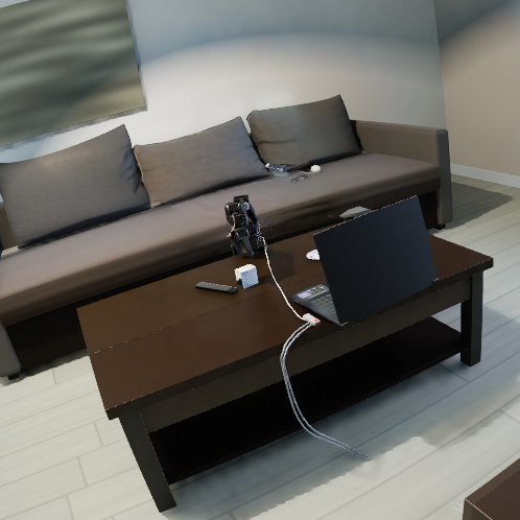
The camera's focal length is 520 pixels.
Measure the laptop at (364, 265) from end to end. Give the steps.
Real size ≈ 43.0 cm
Endpoints: (289, 296), (429, 240)
Apparent size = √((429 − 289)² + (296 − 240)²) = 151 px
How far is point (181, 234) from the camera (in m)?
2.273
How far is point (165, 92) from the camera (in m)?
2.968
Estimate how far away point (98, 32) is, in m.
2.634
